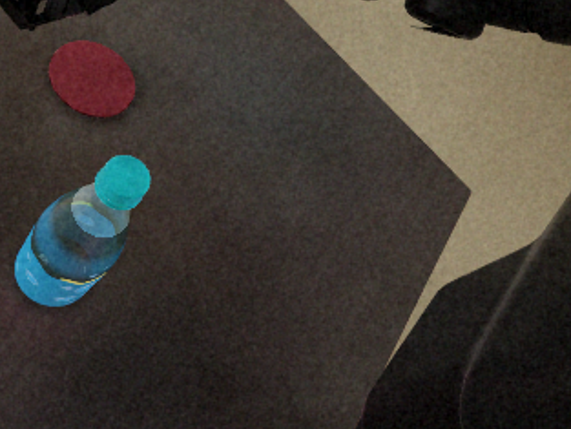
Of the red round coaster @ x=103, y=90 and the spot at pixel x=289, y=77, the one sitting further away is the spot at pixel x=289, y=77.
From the lens, the blue bottle @ x=84, y=229 is about 0.45 meters away.
Between the spot at pixel x=46, y=196 and the spot at pixel x=400, y=225, the one closer to the camera is the spot at pixel x=46, y=196.
Straight-line distance, the red round coaster @ x=103, y=90 to the blue bottle @ x=84, y=229: 0.28 meters.
Between the spot at pixel x=400, y=225 and the spot at pixel x=320, y=282, the distance is 0.16 meters.
The spot at pixel x=442, y=179 lies at roughly 0.92 meters from the camera.
Taking depth into account, the spot at pixel x=442, y=179 and the spot at pixel x=289, y=77 are 0.26 meters apart.
